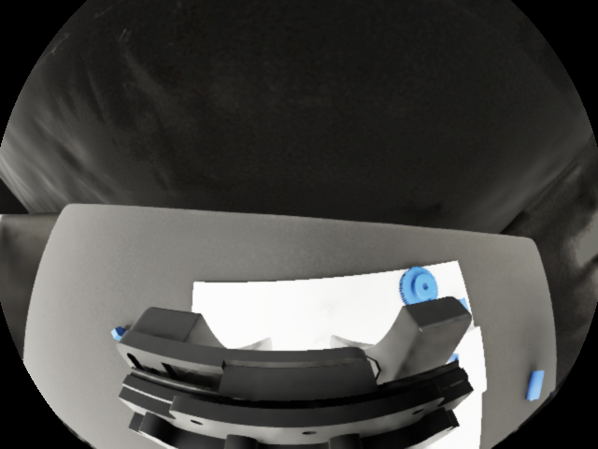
Q1. I need to center on the point at <170, 285>. Shift left or right? Reply in plain English.
A1. Left for the point at <170, 285>.

Q2. Estimate the distance from the fingertips to the point at <164, 209>. Reply in plain English.
A2. I'd put it at 28.1 cm.

Q3. in gripper frame, up/down to the point at <86, 253>? Reply in plain English.
A3. Around 0.7 cm up, I think.

Q4. Along the direction of approach, how far does the point at <170, 285> lie ahead of the tips? Reply in plain English.
A4. Roughly 9.0 cm.

